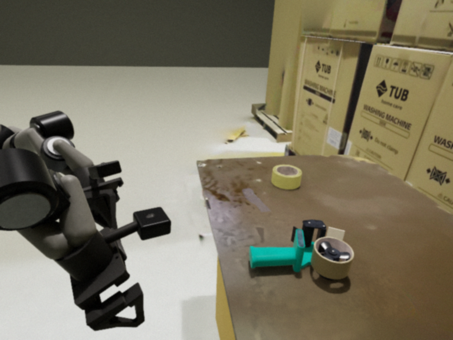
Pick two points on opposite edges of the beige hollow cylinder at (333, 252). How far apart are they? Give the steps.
True size ≈ 9.5 cm
Opposite edges: (326, 277), (337, 238)
Apparent size = √((337 − 326)² + (277 − 238)²) = 41 px
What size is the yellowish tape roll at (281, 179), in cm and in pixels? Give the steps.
True size ≈ 10.0 cm
Opposite edges: (272, 175), (301, 178)
Apparent size = √((301 − 272)² + (178 − 175)²) = 29 px
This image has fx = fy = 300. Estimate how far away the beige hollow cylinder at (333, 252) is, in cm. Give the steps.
Depth = focal length × true size / apparent size = 300 × 9.5 / 41 = 69.5 cm
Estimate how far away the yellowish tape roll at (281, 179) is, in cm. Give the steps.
Depth = focal length × true size / apparent size = 300 × 10.0 / 29 = 103.4 cm
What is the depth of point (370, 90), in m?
1.730
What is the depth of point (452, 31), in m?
1.252
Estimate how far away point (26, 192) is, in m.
0.266
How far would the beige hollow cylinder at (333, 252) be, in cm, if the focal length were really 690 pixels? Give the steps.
Depth = focal length × true size / apparent size = 690 × 9.5 / 41 = 159.9 cm
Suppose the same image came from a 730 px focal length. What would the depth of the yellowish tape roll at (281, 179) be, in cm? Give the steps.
Depth = focal length × true size / apparent size = 730 × 10.0 / 29 = 251.7 cm
